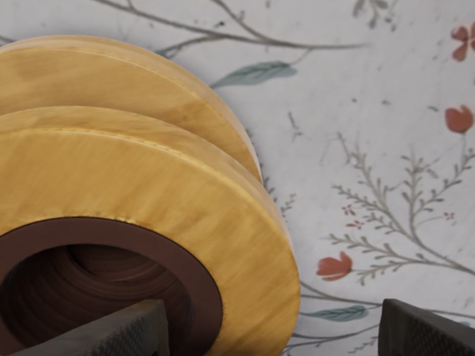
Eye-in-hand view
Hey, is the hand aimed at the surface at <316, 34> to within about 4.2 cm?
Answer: No
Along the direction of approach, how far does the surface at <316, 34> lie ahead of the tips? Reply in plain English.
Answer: Approximately 5.4 cm.
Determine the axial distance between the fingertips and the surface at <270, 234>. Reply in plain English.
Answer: About 0.8 cm, forward only.
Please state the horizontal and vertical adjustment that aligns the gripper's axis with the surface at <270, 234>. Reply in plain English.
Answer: Move 0.1 cm to the left and 1.9 cm up.
